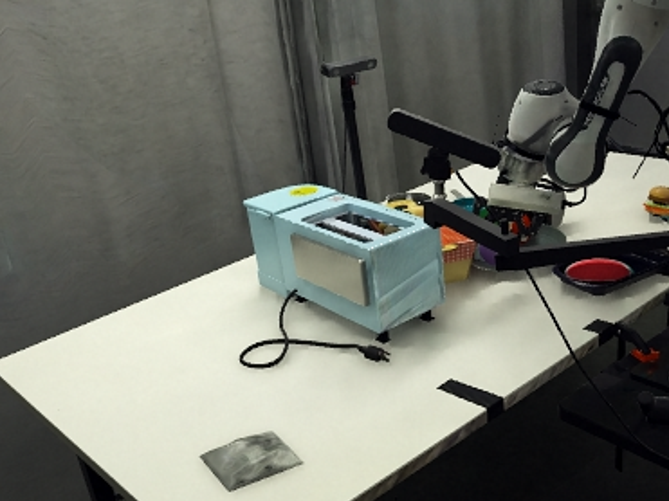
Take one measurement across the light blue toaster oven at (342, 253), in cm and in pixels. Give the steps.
Actual size: about 23.8 cm
Endpoints: (319, 304), (367, 201)
Size in the image = sqrt((367 - 319)^2 + (304 - 201)^2) = 114 px
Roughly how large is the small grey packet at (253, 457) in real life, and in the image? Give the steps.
Actual size: about 12.4 cm
Endpoints: (212, 473), (286, 445)
Size in the image = sqrt((286 - 212)^2 + (473 - 445)^2) = 79 px
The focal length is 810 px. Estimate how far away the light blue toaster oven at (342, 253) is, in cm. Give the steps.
Distance from the camera = focal length * actual size / size in the image = 810 * 23.8 / 114 = 169.1 cm
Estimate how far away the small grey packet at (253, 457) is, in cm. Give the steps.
Distance from the camera = focal length * actual size / size in the image = 810 * 12.4 / 79 = 127.1 cm
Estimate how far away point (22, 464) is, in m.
2.222
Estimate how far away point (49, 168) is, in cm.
209.3
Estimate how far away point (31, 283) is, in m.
2.136
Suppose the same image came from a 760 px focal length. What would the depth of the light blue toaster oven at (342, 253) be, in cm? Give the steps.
Distance from the camera = focal length * actual size / size in the image = 760 * 23.8 / 114 = 158.7 cm
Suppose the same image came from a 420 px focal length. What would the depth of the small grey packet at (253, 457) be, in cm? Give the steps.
Distance from the camera = focal length * actual size / size in the image = 420 * 12.4 / 79 = 65.9 cm
